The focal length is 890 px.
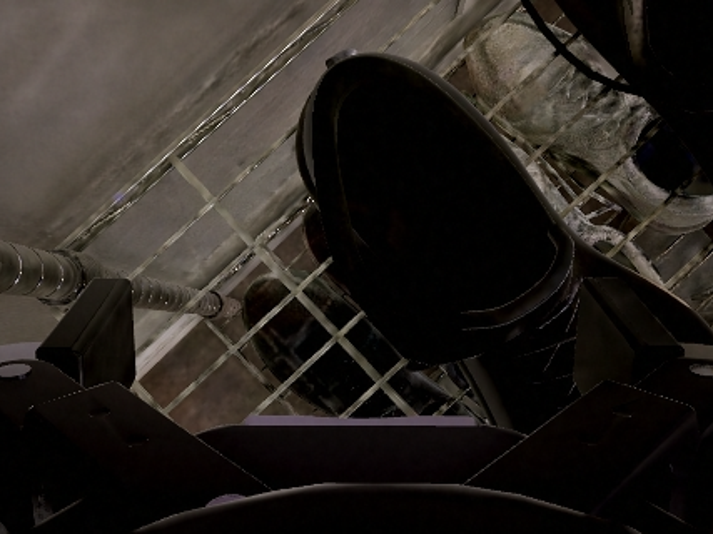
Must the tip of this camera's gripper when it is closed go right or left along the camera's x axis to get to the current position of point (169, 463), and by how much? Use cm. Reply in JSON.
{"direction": "left", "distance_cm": 2.0}

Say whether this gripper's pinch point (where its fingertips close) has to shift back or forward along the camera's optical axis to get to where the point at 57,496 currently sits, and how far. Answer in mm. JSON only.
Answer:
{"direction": "back", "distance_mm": 79}

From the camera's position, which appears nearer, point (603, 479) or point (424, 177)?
point (603, 479)

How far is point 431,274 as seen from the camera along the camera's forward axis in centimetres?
40.3

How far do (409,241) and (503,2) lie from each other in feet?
2.125

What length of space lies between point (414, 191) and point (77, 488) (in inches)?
12.14

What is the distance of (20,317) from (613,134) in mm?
516

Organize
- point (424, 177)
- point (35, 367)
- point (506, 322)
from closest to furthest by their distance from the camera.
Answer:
point (35, 367) < point (506, 322) < point (424, 177)

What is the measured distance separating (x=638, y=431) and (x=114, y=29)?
0.318 meters

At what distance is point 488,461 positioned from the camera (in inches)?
4.06

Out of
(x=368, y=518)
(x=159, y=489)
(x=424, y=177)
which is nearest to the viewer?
(x=368, y=518)

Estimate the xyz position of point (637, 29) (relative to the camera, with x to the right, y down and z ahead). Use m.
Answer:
(0.115, -0.098, 0.367)

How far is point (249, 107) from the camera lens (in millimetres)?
586

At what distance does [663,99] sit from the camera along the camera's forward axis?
0.367 m

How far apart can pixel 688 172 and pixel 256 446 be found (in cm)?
80.8

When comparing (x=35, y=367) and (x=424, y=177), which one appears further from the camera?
(x=424, y=177)

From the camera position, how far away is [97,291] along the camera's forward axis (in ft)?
0.531

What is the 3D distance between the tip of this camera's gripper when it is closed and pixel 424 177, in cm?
22.6

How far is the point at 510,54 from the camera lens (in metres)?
0.822

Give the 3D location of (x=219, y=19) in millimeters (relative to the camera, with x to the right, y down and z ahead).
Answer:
(-68, -123, 440)

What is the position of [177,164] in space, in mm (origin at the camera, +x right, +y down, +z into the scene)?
(-90, -51, 446)

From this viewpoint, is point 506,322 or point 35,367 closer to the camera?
point 35,367

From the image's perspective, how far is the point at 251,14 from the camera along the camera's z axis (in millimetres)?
465

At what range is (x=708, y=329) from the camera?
384 millimetres

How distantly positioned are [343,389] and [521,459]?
2.291ft

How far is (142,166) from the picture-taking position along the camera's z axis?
51.7cm

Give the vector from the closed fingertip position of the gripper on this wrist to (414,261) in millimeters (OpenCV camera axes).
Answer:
(27, -9, 216)
